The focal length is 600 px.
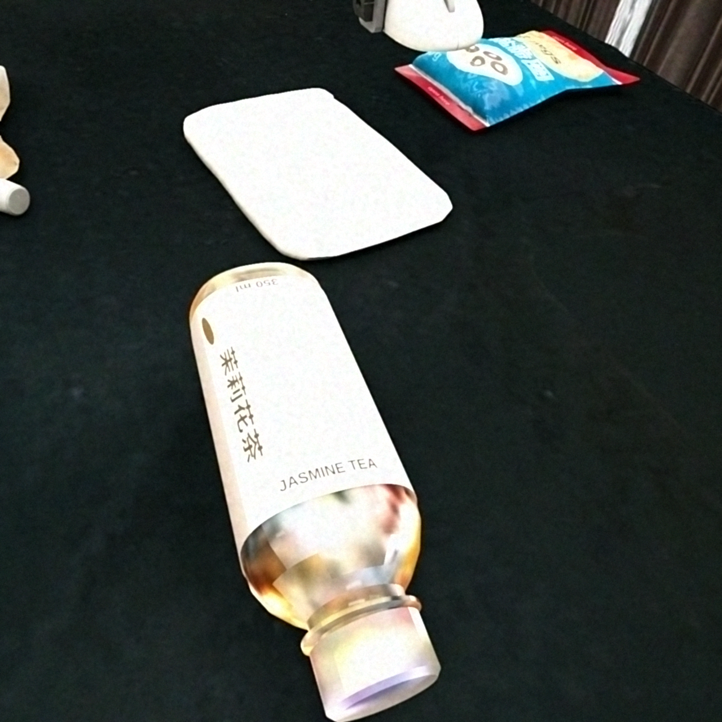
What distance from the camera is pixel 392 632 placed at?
182mm

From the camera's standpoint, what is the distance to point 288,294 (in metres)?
0.26

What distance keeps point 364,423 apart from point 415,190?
0.765ft

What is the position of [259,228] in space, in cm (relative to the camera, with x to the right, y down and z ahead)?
(-6.5, -8.5, 38.2)

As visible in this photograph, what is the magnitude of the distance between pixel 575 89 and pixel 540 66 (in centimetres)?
4.5

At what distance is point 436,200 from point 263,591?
11.38 inches

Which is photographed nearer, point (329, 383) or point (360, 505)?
point (360, 505)

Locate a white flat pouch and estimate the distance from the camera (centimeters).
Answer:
(273, 175), 40.1 centimeters

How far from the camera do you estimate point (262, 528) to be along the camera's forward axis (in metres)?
0.19

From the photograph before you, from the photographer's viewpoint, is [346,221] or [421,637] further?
[346,221]

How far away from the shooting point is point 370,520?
19.3cm

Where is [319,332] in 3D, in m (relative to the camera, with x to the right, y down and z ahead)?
(-0.017, -0.012, 0.245)

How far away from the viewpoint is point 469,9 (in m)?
0.36

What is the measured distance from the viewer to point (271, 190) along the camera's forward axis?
1.275 feet

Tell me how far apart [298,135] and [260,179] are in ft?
0.21

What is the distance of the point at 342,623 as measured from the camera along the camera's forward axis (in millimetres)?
187

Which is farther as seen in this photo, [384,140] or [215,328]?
[384,140]

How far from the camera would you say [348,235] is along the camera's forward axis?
1.218 ft

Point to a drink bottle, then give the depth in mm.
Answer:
(278,453), 204 mm
